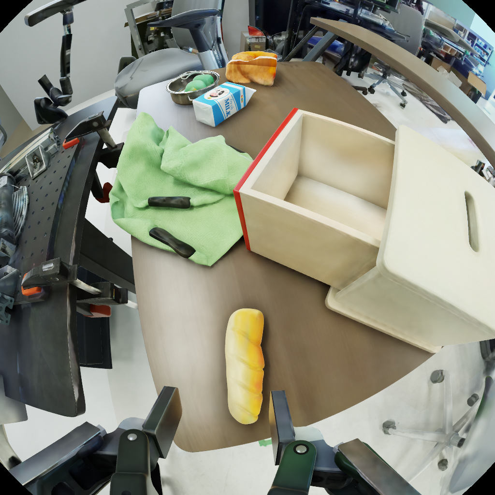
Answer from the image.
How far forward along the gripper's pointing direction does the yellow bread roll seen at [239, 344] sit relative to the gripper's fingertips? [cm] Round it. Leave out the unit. 6
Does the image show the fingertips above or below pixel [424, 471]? above
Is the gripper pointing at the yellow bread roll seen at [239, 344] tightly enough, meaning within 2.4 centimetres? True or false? true
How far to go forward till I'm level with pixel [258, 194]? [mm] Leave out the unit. 36
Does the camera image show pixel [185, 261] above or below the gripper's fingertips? above
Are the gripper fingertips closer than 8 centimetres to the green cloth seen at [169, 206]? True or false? false
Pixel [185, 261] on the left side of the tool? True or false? true
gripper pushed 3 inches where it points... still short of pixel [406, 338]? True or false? false
